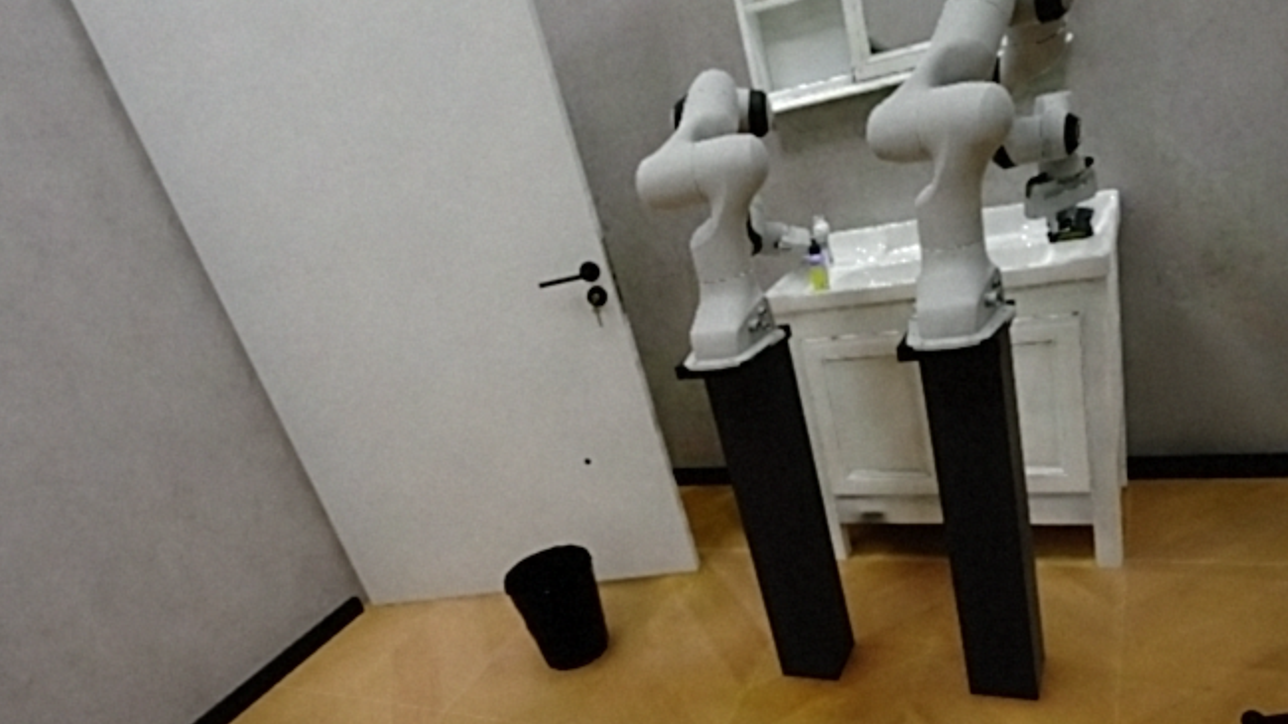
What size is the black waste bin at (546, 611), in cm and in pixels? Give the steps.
True size ~ 33.9 cm
Edge pixels: (537, 551), (592, 662)
Apparent size = sqrt((592 - 537)**2 + (662 - 551)**2) = 124 px
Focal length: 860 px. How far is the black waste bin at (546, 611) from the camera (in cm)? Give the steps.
Depth = focal length * true size / apparent size = 860 * 33.9 / 124 = 235.1 cm
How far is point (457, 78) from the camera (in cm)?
205.3
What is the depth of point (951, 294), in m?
1.424
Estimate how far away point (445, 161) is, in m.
2.149
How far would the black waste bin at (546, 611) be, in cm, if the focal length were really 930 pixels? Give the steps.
Depth = focal length * true size / apparent size = 930 * 33.9 / 124 = 254.2 cm
